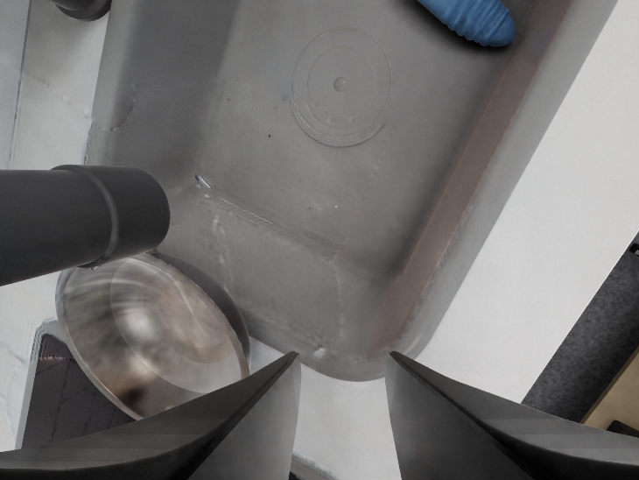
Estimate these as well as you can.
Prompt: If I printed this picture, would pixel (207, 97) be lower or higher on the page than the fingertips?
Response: In the picture, pixel (207, 97) appears higher than the fingertips.

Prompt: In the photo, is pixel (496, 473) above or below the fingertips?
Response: Pixel (496, 473) appears below the fingertips in the photo.

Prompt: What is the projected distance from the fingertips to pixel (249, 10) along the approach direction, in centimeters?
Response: In the pointing direction, the distance still to close between the jaws and pixel (249, 10) is 18.1 centimeters.

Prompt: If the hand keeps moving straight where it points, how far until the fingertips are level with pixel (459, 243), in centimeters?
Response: Pixel (459, 243) lies ahead of the gripper tips, along the gripper axis, by 4.7 centimeters.

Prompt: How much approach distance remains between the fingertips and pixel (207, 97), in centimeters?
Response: The approach depth from the fingertips to pixel (207, 97) is about 16.0 centimeters.

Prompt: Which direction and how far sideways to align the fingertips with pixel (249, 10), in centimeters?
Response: The lateral shift required before the jaws line up with pixel (249, 10) is 5.2 centimeters left.

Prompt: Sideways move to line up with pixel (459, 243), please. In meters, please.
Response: Measured sideways from the fingers, the position of pixel (459, 243) is 0.046 meters right.

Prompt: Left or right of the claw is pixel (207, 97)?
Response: Relative to my fingers, pixel (207, 97) is on my left.

